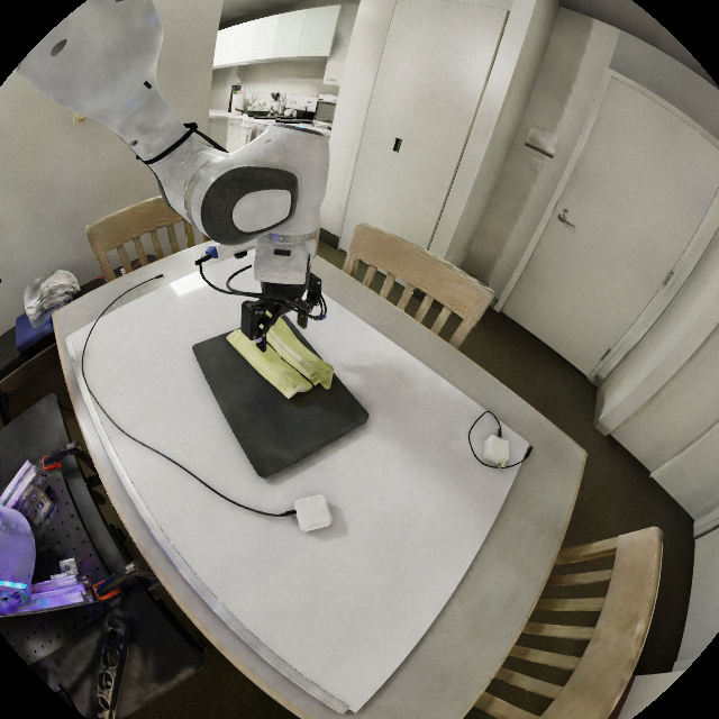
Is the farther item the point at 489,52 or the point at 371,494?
the point at 489,52

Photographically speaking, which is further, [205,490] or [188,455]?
[188,455]

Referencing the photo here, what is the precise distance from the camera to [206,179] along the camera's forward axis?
0.240 meters

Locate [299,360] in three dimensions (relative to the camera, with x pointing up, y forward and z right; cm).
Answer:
(-0.1, 52.8, -10.3)

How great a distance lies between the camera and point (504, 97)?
1111 mm

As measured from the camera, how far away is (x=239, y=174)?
0.242 m

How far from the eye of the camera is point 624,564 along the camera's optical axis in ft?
1.116

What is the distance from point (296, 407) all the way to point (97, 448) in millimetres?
373

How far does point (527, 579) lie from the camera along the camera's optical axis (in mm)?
383

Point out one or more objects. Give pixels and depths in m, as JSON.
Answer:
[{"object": "chair", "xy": [630, 574], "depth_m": 0.308}, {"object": "black laptop", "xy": [292, 427], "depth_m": 0.487}, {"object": "white charger", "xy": [315, 517], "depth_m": 0.385}, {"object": "yellow green cloth", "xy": [283, 338], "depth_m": 0.554}]

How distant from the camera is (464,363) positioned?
70.8cm

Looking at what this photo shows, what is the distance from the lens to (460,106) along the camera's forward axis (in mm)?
1294

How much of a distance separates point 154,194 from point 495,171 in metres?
2.080

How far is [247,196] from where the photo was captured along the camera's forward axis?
0.832 ft

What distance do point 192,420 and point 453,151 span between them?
187.1 centimetres

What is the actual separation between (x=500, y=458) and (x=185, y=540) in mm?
538

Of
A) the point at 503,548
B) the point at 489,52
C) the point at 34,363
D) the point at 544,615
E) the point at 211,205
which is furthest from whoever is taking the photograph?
the point at 34,363

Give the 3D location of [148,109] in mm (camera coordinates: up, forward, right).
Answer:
(254, 190, -214)
